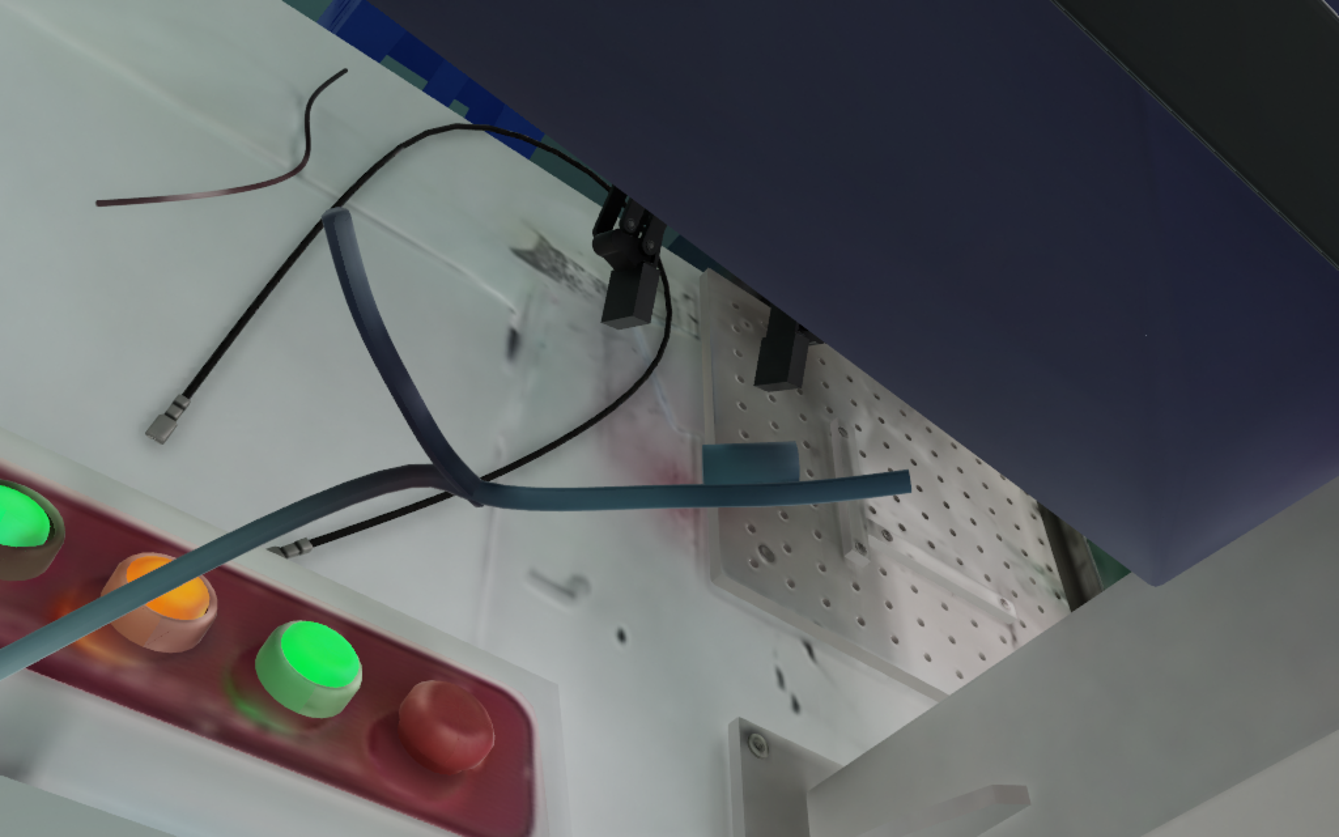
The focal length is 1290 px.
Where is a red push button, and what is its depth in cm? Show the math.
Pixel: (443, 721)
Edges: (404, 698), (484, 758)
Span in pixels = √((484 − 404)² + (758 − 698)²) = 100 px
Actual span ≈ 3.2 cm
Depth = focal length × actual span ÷ span in pixels = 1290 × 3.2 ÷ 100 = 41.3 cm
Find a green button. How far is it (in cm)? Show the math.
Pixel: (341, 663)
Edges: (286, 629), (352, 678)
Span in pixels = √((352 − 286)² + (678 − 629)²) = 82 px
Actual span ≈ 2.6 cm
Depth = focal length × actual span ÷ span in pixels = 1290 × 2.6 ÷ 82 = 40.9 cm
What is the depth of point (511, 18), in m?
0.316
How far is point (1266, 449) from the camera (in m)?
0.388
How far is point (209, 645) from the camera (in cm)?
39.0
